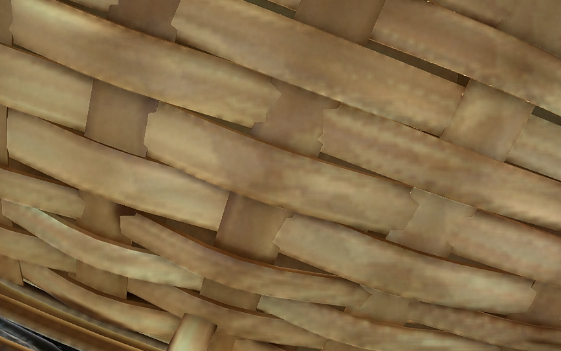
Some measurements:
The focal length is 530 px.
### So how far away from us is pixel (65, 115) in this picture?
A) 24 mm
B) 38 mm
B

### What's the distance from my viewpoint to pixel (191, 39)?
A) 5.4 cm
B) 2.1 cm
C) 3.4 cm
C

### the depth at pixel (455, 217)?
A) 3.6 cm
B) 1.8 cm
A

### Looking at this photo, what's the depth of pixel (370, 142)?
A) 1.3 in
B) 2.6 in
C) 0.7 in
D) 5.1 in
A

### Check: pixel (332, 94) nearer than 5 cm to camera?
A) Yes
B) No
A

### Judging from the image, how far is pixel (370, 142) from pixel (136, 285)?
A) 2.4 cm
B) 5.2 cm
A

